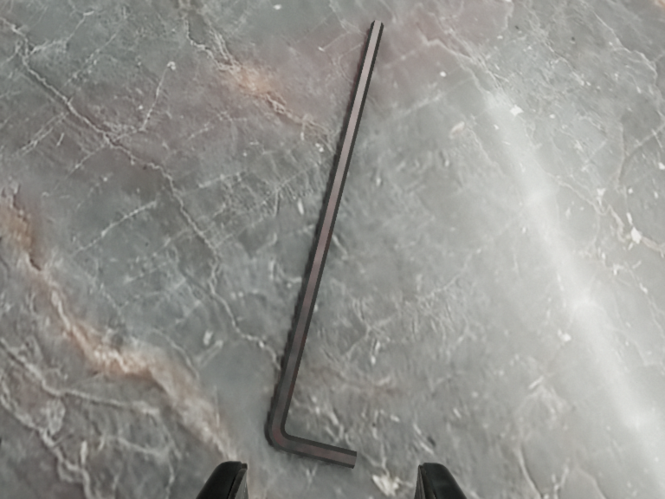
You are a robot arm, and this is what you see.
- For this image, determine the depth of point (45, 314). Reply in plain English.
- Maybe 177 mm.
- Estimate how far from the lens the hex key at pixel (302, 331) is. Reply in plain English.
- 175 mm, roughly.
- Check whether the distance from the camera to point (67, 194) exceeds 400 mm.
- Nope
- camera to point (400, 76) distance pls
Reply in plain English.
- 208 mm, roughly.
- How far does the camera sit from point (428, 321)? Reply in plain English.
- Estimated at 183 mm.
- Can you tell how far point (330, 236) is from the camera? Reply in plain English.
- Roughly 186 mm from the viewpoint.
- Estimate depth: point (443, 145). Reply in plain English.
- The depth is 201 mm.
